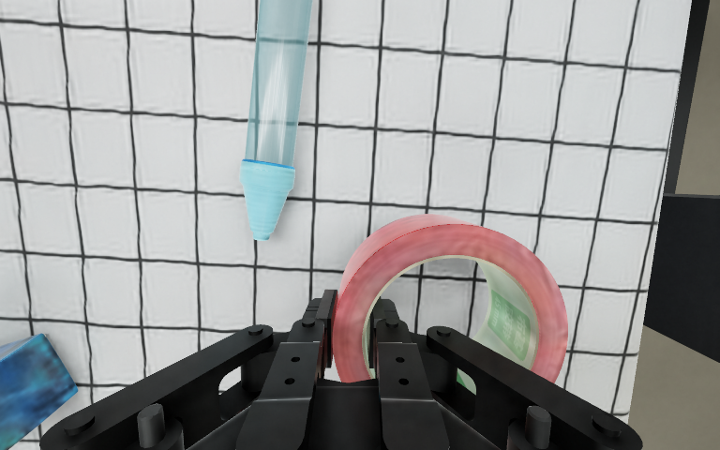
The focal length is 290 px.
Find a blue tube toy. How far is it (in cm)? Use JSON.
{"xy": [265, 197], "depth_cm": 16.0}
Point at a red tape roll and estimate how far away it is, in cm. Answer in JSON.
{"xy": [515, 273], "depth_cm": 11.9}
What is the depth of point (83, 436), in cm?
6.1
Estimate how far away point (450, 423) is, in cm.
6.6
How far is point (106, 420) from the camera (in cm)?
6.5
